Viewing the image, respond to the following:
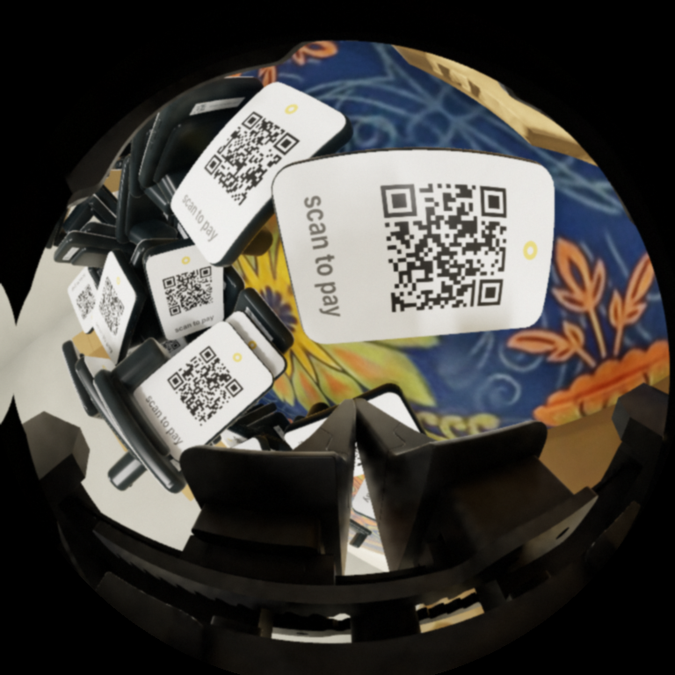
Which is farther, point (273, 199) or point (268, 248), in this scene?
point (268, 248)

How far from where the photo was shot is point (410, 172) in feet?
0.28

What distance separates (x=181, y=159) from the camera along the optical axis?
6.57 inches

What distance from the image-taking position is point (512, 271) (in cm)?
10.2

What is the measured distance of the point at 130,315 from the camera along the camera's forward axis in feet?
0.73

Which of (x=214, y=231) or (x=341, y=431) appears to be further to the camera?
(x=214, y=231)

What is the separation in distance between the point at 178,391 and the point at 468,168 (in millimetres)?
299

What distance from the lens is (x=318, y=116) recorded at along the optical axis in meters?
0.12

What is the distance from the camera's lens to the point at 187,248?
218 mm

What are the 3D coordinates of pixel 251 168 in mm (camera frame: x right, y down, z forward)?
(-62, -122, 138)

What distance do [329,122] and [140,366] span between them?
0.28m

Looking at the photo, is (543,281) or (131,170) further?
(131,170)

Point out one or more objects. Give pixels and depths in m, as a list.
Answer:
- heaped payment terminal (230, 226): 0.151 m

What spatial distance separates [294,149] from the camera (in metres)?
0.13

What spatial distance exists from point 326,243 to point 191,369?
21.2 cm

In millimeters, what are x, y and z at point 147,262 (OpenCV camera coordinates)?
(-201, -79, 192)

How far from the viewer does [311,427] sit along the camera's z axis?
25.4cm

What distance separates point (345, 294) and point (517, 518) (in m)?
0.11
